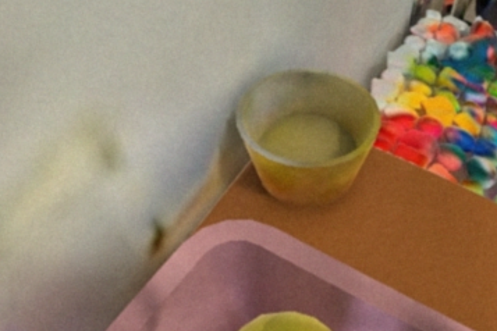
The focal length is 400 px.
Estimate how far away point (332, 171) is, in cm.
23.3
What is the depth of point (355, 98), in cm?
26.8
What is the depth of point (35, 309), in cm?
17.7
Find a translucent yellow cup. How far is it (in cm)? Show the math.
Location: (300, 118)
Edges: (286, 70), (342, 195)
Size in the image = sqrt((342 - 286)**2 + (195 - 70)**2) = 137 px
Actual size ~ 9.6 cm
Depth = focal length * actual size / size in the image = 400 * 9.6 / 137 = 28.0 cm
